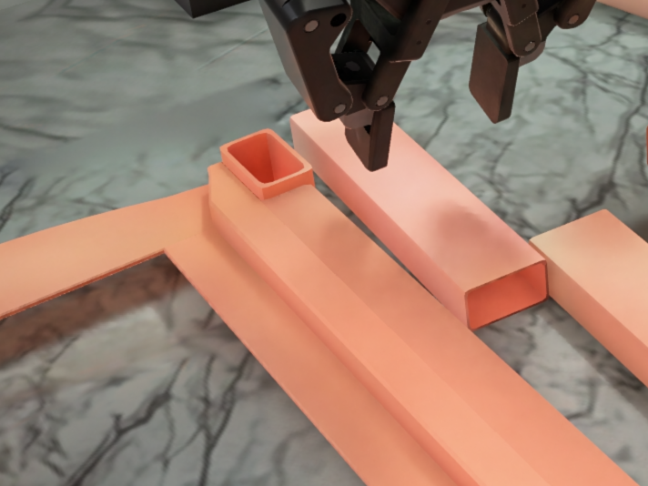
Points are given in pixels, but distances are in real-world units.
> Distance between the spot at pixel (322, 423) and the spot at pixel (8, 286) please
around 159 mm
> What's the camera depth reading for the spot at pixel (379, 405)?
around 557 mm
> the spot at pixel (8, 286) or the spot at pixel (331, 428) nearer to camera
the spot at pixel (331, 428)
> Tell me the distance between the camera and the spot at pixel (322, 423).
around 553 mm
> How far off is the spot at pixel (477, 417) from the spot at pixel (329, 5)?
around 140 mm
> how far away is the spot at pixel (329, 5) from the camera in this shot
around 522 mm
